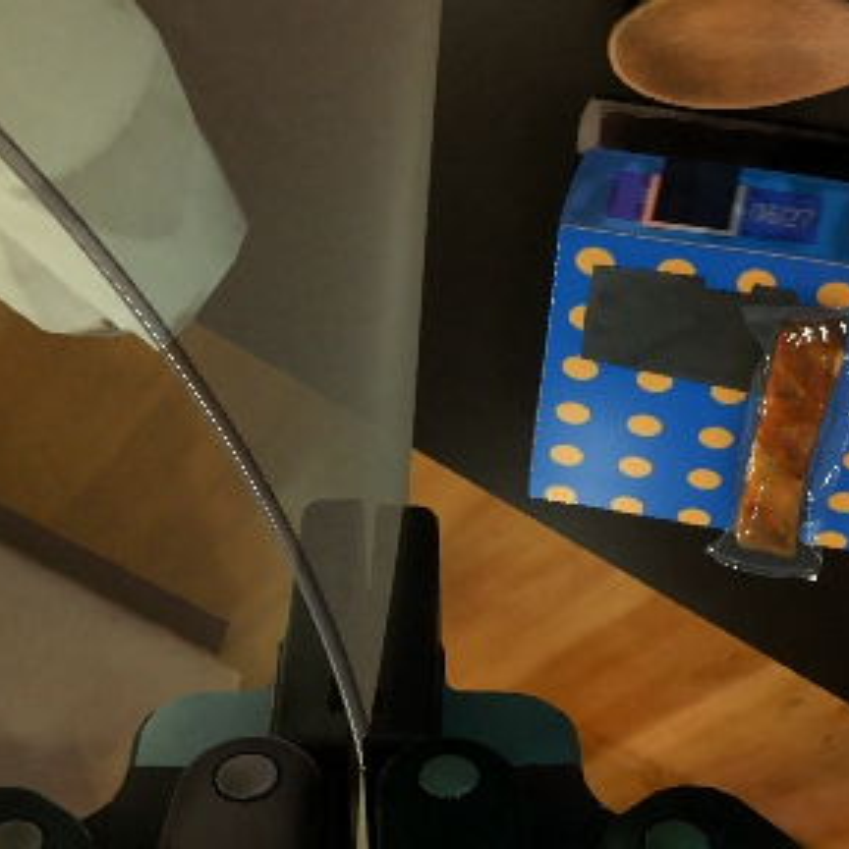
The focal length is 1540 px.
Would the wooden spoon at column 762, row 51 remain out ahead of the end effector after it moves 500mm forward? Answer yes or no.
no
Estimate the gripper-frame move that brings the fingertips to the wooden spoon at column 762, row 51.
right 113mm; down 58mm; forward 360mm
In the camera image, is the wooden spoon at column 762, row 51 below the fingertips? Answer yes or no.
no
